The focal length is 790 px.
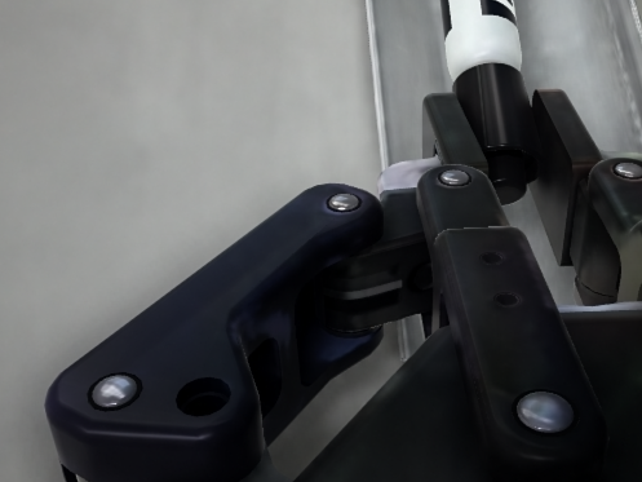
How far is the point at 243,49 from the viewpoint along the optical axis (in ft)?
0.551

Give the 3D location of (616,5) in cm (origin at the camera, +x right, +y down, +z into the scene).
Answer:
(6.8, -5.4, 17.6)

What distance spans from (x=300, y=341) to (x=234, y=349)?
3.7 centimetres

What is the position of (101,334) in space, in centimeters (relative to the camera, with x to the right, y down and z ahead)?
(-3.4, 1.4, 12.5)

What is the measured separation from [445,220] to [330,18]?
0.094 m

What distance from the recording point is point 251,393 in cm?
8.7

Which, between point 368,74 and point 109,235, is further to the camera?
point 368,74

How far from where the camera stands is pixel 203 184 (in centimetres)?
14.8

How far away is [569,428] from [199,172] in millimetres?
93

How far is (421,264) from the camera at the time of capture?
4.92 inches

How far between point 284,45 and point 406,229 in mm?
71

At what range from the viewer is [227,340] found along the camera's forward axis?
9.5 cm

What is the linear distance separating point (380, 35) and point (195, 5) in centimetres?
5.4

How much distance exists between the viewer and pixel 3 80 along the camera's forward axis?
5.08 inches

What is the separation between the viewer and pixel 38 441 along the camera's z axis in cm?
11.3

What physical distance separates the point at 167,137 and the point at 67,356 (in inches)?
1.79

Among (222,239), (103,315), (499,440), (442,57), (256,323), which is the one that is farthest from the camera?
(442,57)

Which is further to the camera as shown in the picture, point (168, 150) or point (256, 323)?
point (168, 150)

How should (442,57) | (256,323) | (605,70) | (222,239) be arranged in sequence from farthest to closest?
(442,57), (605,70), (222,239), (256,323)

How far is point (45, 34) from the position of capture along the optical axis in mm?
137

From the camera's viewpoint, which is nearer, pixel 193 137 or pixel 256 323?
pixel 256 323

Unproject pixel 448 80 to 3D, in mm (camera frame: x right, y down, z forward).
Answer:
(34, -43, 210)

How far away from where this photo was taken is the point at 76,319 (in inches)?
4.84
